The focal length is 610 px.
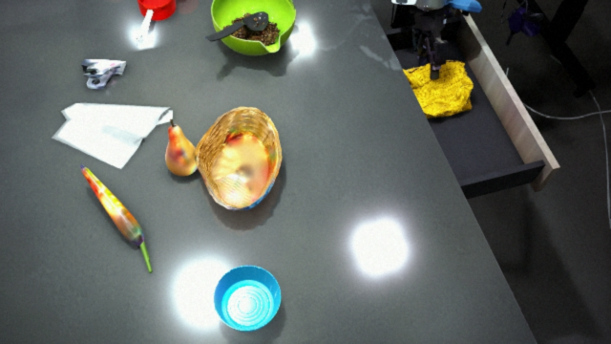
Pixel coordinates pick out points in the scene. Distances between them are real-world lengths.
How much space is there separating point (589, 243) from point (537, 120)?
0.551 meters

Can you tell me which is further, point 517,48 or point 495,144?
point 517,48

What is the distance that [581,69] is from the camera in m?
2.520

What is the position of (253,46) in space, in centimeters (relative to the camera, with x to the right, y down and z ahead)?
(-11.2, -27.0, 131.4)

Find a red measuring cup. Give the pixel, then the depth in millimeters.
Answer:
(152, 8), 1392 millimeters

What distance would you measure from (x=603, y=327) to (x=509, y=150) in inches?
38.94

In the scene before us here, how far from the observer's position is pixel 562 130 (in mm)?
2490

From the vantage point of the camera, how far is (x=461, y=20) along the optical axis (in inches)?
62.24

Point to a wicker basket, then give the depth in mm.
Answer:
[238,176], 1229 mm

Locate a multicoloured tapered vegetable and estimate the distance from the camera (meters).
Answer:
(129, 233), 1.122 meters

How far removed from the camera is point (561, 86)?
2.610m

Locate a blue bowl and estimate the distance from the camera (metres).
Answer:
(237, 307), 1.092 metres

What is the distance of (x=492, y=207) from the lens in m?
2.284

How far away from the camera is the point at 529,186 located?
2342 millimetres

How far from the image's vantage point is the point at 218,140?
1245 millimetres

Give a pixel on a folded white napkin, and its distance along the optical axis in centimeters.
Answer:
(91, 130), 126.3 centimeters

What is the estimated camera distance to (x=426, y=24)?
141.8 centimetres

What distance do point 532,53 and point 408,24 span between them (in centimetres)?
84.7

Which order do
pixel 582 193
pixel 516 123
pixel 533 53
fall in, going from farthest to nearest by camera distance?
1. pixel 533 53
2. pixel 582 193
3. pixel 516 123

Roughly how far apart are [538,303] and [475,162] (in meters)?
0.908

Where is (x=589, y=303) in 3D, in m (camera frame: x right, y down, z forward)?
(0.982, 0.454, 2.114)

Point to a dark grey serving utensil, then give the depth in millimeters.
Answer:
(229, 31), 1309 millimeters

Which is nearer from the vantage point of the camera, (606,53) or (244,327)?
(244,327)
